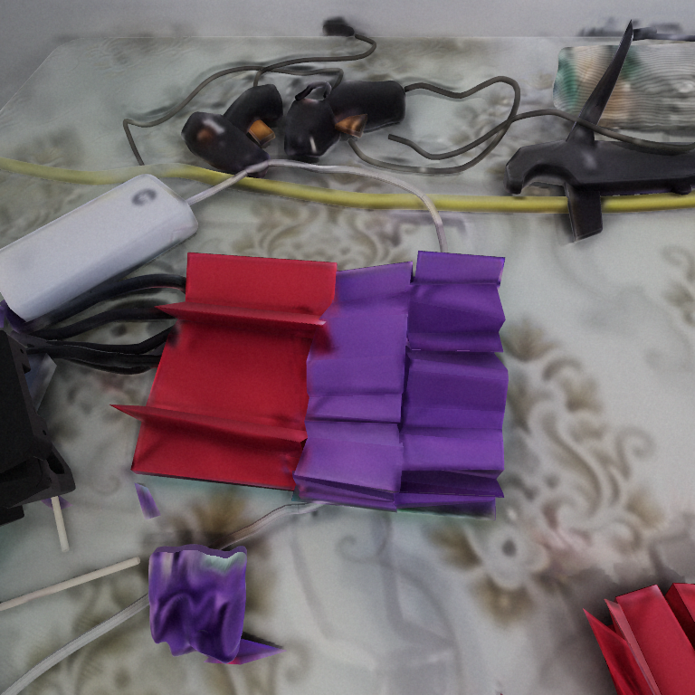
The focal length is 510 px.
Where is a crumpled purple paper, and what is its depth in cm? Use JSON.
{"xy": [200, 618], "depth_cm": 23.5}
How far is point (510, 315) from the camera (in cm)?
34.9
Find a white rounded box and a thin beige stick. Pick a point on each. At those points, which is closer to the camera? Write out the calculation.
White rounded box: at (52, 254), depth ≈ 39.7 cm
Thin beige stick: at (130, 564), depth ≈ 28.7 cm
Compare the depths: 28.7 < 39.7
Answer: thin beige stick
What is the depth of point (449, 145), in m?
0.454
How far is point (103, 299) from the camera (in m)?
0.388
